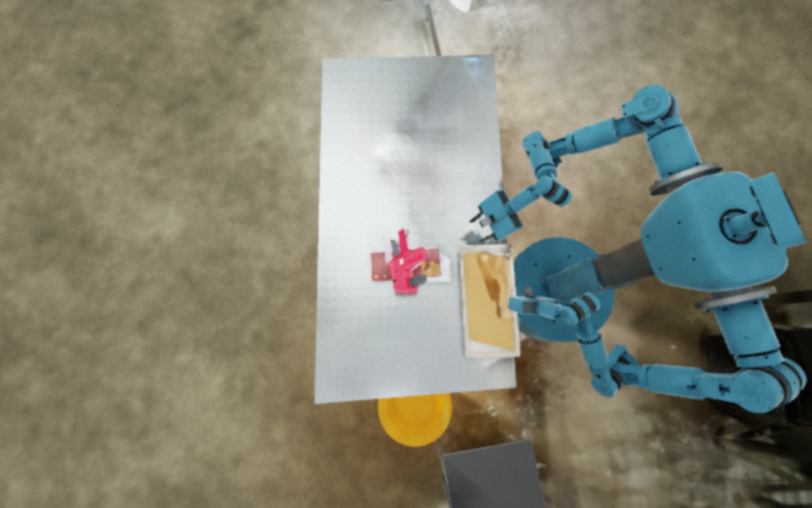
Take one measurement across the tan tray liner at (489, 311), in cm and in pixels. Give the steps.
Physical size ≈ 34.2 cm
Edges: (485, 251), (492, 345)
Size in pixels = sqrt((492 - 485)^2 + (345 - 251)^2) = 94 px
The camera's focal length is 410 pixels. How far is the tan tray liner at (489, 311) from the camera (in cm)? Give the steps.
Distance = focal length * physical size / size in pixels = 410 * 34.2 / 94 = 149.2 cm
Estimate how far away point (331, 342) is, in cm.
151.2
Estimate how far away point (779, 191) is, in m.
0.840
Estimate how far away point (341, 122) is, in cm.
169.6
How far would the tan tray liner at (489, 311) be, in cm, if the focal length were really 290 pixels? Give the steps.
Distance = focal length * physical size / size in pixels = 290 * 34.2 / 94 = 105.5 cm
